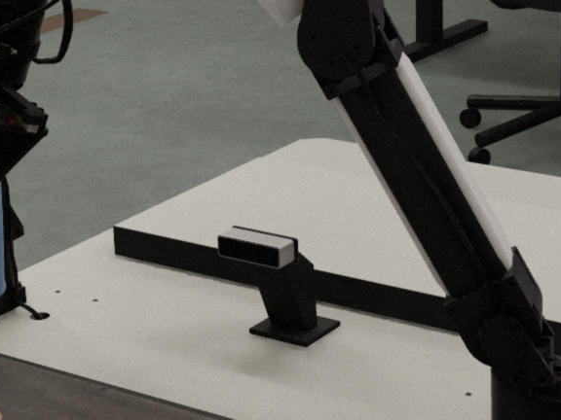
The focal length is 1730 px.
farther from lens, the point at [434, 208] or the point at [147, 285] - The point at [147, 285].
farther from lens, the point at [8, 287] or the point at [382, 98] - The point at [8, 287].
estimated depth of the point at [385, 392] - 1.51 m.
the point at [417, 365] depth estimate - 1.56 m.
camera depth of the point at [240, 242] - 1.56 m.
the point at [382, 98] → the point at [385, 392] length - 0.33 m.
